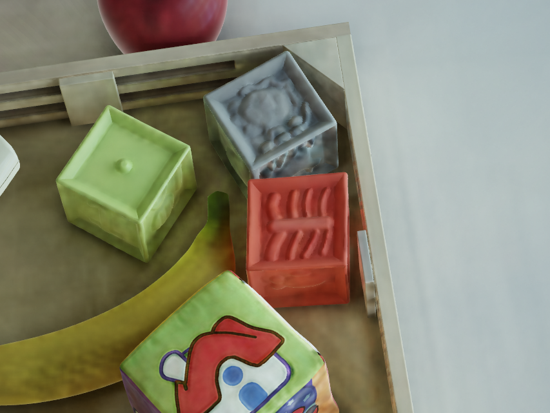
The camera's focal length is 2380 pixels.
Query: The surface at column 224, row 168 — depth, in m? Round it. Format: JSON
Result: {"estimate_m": 1.3}
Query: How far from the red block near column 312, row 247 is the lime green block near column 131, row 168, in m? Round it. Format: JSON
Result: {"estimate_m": 0.1}
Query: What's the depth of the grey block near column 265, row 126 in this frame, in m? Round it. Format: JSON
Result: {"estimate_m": 1.3}
